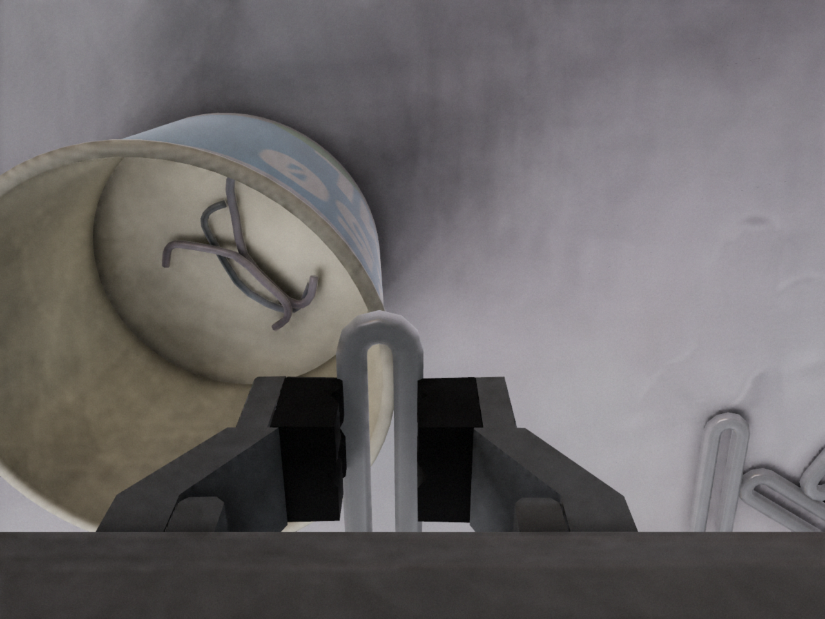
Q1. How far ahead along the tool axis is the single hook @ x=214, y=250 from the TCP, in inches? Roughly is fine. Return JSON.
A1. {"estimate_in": 3}

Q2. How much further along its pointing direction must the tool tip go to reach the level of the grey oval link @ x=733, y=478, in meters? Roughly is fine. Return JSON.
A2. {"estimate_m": 0.08}

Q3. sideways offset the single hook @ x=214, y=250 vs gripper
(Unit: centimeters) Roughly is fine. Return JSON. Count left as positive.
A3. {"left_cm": 5}

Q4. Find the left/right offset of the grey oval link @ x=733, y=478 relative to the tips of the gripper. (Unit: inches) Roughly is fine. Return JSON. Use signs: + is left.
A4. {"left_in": -4}

